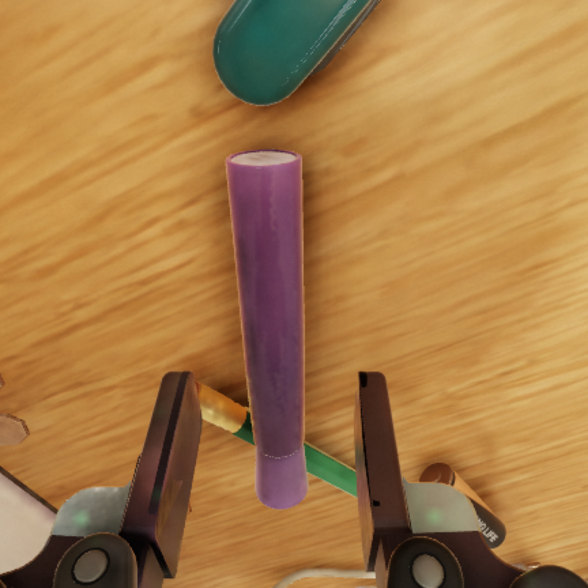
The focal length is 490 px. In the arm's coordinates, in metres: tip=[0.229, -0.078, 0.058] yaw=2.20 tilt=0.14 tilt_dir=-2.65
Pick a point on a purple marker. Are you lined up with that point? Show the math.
Purple marker: at (275, 319)
Where the gripper would land: (279, 350)
Offset right in the image ≈ -0.002 m
Offset up in the image ≈ 0.010 m
Image right, in the arm's axes = (cos(yaw), sin(yaw)) = (cos(2.20), sin(2.20)) = (-0.589, 0.808)
Image up, in the arm's axes = (-sin(yaw), cos(yaw)) = (-0.808, -0.589)
Move = offset right × image right + offset up × image up = -0.002 × (-0.589, 0.808) + 0.010 × (-0.808, -0.589) = (-0.007, -0.008) m
Goal = tip + move = (0.229, -0.078) + (-0.007, -0.008) = (0.222, -0.086) m
Length of the move = √((-0.007)² + (-0.008)²) = 0.011 m
Lined up (within 0.02 m)? 0.011 < 0.02, so yes
